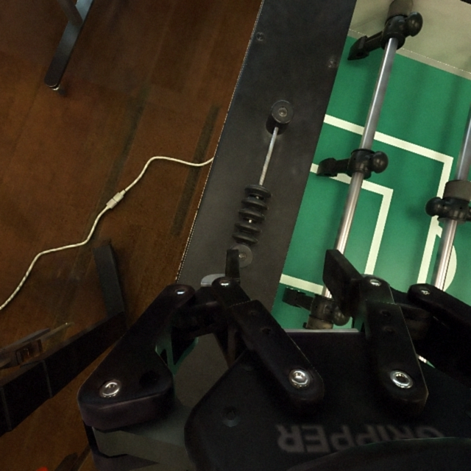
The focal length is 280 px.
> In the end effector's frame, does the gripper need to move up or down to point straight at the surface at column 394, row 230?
Down
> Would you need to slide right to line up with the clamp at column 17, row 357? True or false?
False
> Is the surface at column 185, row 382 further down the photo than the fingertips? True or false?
True
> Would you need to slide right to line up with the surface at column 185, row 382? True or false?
False
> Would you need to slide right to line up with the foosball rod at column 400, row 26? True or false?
True
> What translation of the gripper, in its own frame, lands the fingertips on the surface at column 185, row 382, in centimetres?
Left by 8 cm, down by 19 cm, forward by 8 cm
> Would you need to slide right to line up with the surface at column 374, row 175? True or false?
True
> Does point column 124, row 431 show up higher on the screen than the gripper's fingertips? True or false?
False
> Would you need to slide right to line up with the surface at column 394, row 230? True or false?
True
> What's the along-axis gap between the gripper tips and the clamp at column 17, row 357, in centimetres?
13 cm
